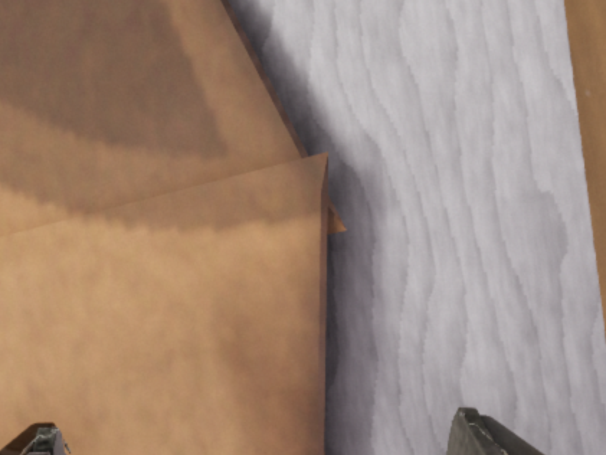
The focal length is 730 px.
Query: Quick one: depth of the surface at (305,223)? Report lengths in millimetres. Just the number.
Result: 118
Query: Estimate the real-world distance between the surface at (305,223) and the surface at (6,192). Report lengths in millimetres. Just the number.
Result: 51
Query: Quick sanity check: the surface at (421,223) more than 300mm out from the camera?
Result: no
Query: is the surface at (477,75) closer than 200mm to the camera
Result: yes
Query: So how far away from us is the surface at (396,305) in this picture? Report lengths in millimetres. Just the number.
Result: 133
